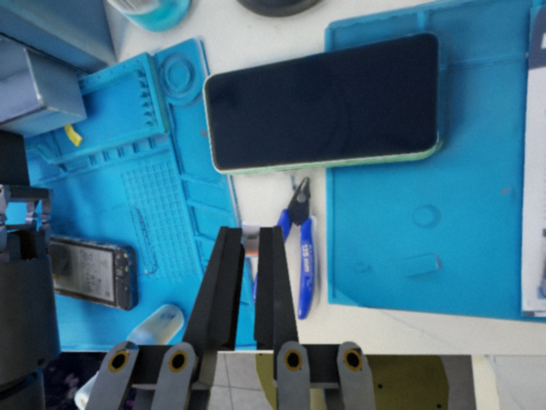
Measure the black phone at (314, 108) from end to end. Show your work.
Real span: about 16.3 cm
Opposite edges: (207, 123), (439, 91)
Span in the image = sqrt((439 - 207)^2 + (123 - 91)^2) = 234 px
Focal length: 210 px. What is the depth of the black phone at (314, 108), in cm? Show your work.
Distance = focal length * real span / span in the image = 210 * 16.3 / 234 = 14.6 cm
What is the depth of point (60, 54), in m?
0.17
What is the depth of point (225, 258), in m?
0.10
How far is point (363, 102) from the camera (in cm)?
14.2
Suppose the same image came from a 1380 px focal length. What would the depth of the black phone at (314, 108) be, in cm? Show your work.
Distance = focal length * real span / span in the image = 1380 * 16.3 / 234 = 96.1 cm
